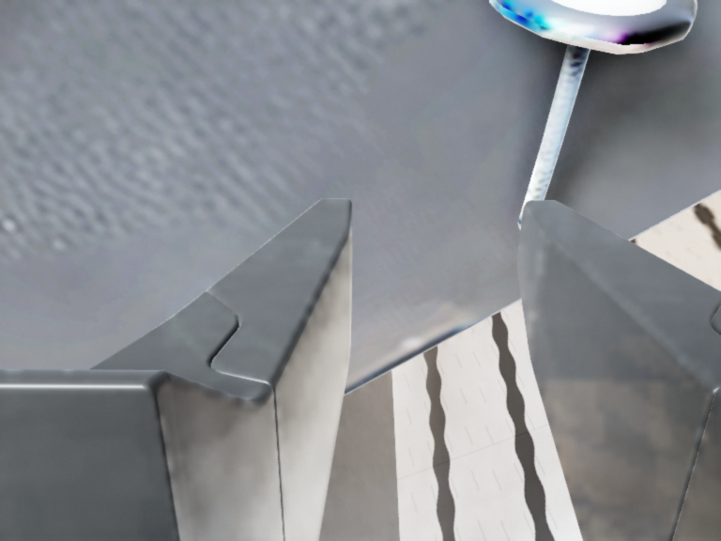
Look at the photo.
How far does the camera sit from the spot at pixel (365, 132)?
6.3 in
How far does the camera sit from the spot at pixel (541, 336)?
3.9 in
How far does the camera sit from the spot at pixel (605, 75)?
6.1 in
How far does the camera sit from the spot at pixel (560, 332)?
3.6 in
